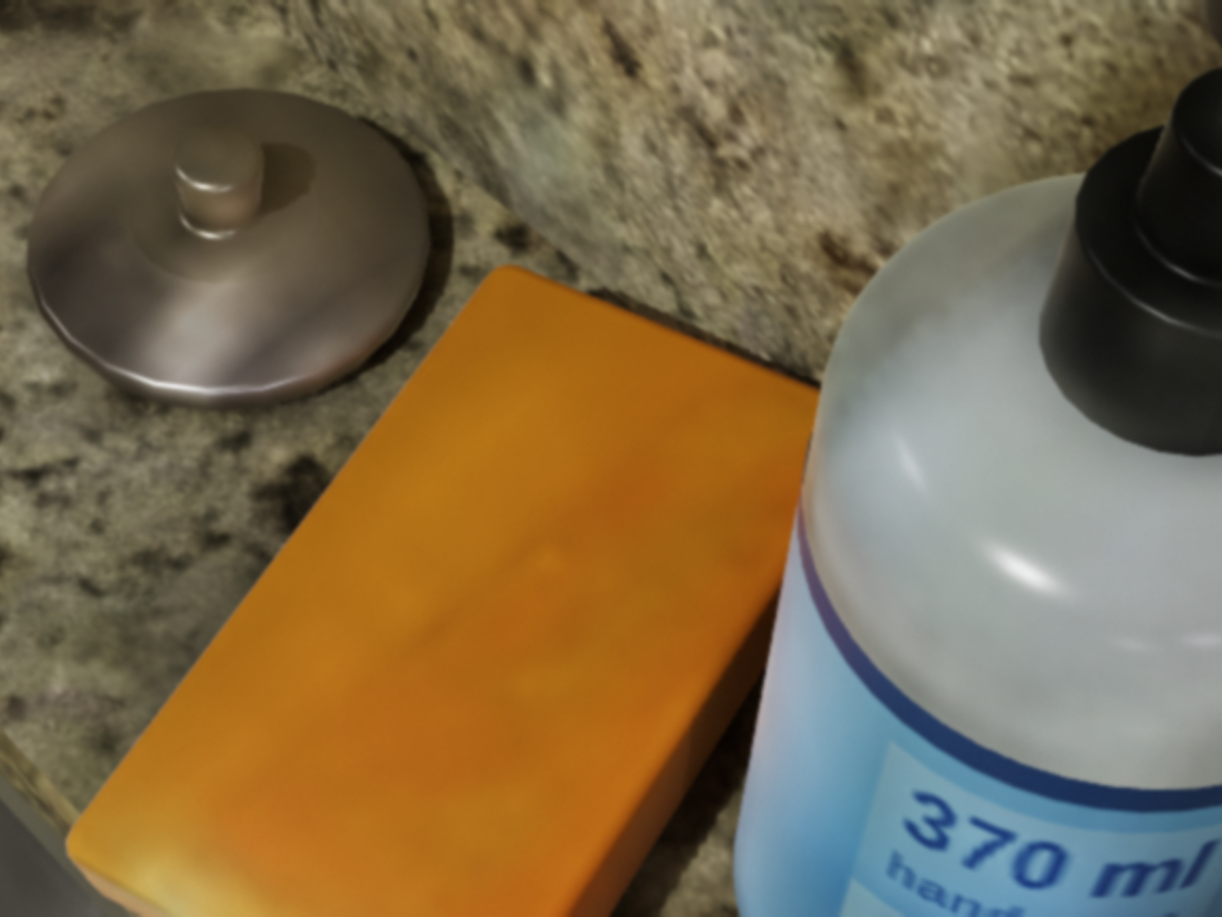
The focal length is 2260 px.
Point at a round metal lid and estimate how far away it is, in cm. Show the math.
Pixel: (247, 264)
Opposite edges: (25, 266), (428, 232)
Size in pixels = √((428 − 25)² + (266 − 232)²) = 404 px
Actual size ≈ 6.8 cm
Distance from the camera = focal length × actual size / size in pixels = 2260 × 6.8 / 404 = 38.0 cm
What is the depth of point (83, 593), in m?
0.353
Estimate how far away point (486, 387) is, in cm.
34.2
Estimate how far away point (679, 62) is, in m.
0.330
